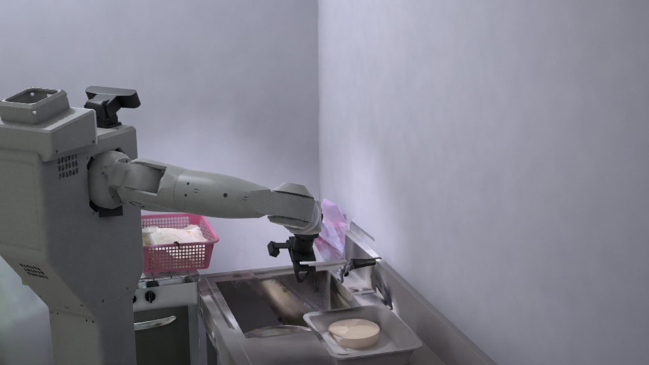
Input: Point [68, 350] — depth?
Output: 9.0 feet
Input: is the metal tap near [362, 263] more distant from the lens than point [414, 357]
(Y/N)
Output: Y
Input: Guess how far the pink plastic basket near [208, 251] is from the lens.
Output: 10.8 feet
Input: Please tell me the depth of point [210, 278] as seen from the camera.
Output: 11.3 feet
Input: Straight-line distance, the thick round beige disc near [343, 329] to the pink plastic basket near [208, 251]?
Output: 2.0 feet
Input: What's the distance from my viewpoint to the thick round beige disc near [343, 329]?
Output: 9.5 feet
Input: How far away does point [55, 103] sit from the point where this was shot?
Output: 8.1 feet
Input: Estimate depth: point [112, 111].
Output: 8.9 feet
